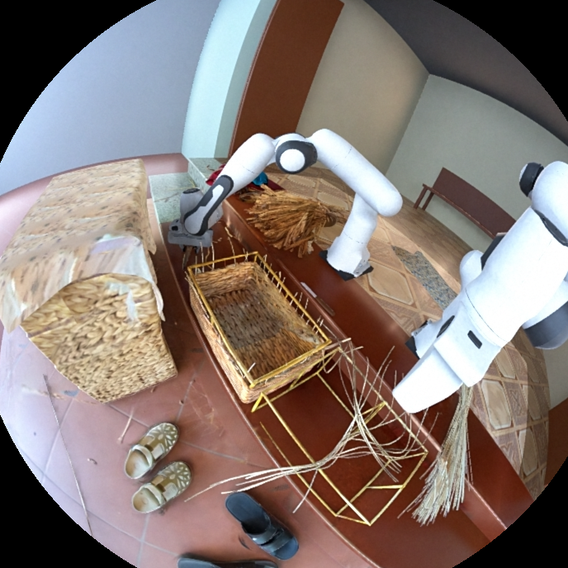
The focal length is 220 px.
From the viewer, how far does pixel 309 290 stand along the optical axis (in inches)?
29.14

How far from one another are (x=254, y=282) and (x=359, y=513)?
78.7 centimetres

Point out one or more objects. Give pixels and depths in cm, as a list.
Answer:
- woven brown basket (242,308): 78.4 cm
- patterned sandals (167,432): 49.4 cm
- dark sandal (257,525): 35.0 cm

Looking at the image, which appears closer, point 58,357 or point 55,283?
point 55,283

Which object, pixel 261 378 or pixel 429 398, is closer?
pixel 429 398

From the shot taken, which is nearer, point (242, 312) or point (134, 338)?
point (134, 338)

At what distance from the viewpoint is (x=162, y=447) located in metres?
0.47

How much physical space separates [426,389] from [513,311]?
4.73 inches

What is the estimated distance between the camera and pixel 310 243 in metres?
0.95

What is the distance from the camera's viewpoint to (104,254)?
0.26m

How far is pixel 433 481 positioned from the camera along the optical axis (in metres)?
0.31

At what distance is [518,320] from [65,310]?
2.144 feet

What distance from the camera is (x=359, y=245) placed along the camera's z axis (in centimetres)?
78.4

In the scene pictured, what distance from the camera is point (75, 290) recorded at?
10.23 inches

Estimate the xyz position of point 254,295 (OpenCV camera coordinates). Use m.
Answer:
(-0.112, 0.046, 0.841)

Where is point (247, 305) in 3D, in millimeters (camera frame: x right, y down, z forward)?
(-135, 77, 801)

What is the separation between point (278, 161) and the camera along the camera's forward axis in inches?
21.54

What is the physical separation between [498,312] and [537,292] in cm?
4.8
